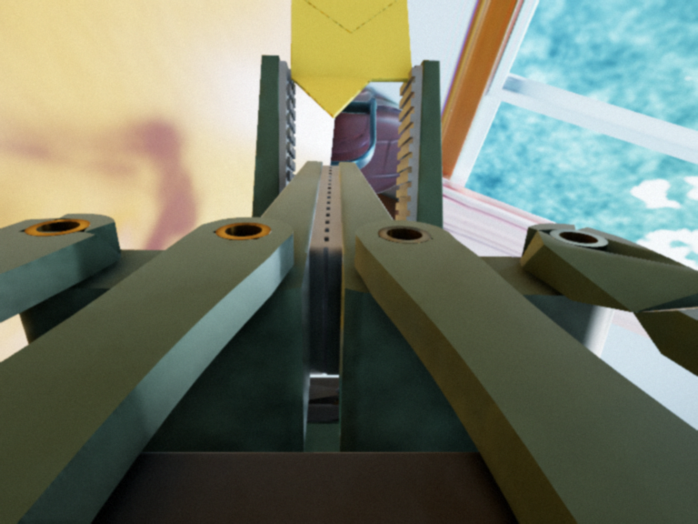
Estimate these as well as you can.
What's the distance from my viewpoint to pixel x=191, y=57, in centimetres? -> Roughly 23.8 cm.
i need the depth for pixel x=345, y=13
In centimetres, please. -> Roughly 12.7 cm.
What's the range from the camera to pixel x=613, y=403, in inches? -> Roughly 0.9 in.
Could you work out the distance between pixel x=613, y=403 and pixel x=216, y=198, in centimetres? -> Roughly 32.8 cm.
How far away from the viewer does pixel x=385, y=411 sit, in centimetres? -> Roughly 4.9 cm.
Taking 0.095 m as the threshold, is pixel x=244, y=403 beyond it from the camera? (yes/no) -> No.
